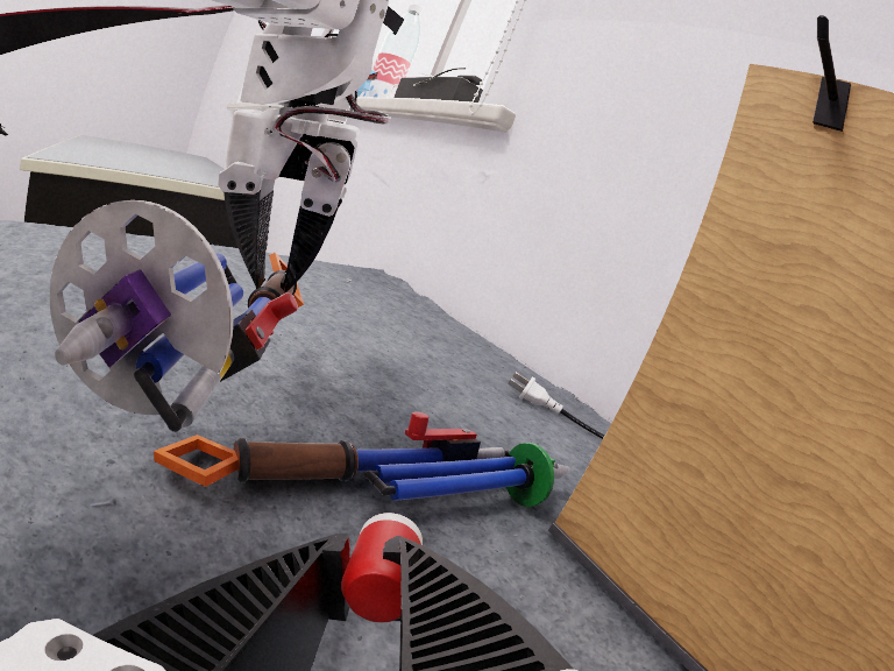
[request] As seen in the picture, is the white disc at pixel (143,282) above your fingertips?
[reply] yes
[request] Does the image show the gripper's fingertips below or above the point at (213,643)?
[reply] above
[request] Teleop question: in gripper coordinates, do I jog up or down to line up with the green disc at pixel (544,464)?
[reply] down
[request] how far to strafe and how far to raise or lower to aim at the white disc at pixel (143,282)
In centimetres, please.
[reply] 7.7 to the left, 6.2 up
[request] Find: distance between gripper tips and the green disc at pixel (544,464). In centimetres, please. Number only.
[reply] 15.0
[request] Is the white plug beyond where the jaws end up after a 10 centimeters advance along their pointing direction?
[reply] yes
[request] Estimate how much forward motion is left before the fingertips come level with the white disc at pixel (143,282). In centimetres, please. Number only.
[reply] 1.4
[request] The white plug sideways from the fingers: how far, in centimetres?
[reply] 8.0 to the right
